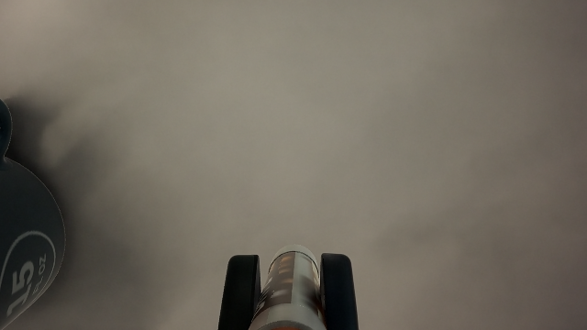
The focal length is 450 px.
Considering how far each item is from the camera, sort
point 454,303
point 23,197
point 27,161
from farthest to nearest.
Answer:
point 454,303, point 27,161, point 23,197

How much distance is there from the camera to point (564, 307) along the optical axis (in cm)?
26.8

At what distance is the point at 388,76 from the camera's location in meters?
0.24

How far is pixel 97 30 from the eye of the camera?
234mm

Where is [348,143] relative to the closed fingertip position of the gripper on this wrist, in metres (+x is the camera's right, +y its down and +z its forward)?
(0.031, -0.041, 0.133)

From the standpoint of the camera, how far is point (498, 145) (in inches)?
9.88

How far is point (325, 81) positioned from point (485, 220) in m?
0.12

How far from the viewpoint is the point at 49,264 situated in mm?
231

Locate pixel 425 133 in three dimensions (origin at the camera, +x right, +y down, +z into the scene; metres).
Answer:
(0.073, -0.018, 0.249)

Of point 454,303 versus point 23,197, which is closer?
point 23,197

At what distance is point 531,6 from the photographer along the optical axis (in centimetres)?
24.0

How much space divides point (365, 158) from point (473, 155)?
61 millimetres

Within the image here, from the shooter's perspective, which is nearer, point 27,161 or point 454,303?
point 27,161

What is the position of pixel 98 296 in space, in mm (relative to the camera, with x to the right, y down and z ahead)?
(-112, 76, 257)

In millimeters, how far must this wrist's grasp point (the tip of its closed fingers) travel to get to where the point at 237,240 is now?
143

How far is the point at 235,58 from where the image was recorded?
0.24 metres

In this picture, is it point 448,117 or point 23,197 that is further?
point 448,117

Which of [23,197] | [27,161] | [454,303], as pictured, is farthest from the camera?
[454,303]

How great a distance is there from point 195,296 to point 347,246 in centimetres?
9.3

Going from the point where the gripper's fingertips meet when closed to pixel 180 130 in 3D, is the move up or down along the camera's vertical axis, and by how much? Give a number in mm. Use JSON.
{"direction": "up", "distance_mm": 48}

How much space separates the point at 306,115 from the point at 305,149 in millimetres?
19

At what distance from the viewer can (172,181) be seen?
248mm

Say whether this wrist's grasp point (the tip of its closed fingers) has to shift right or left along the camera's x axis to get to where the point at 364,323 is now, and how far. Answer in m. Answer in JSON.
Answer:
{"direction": "right", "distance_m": 0.043}

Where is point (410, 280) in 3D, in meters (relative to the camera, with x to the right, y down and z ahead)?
(0.069, 0.068, 0.262)

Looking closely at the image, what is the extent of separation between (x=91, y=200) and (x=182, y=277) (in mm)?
67

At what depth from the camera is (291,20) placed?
237 millimetres

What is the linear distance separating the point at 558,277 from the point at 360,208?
0.13m
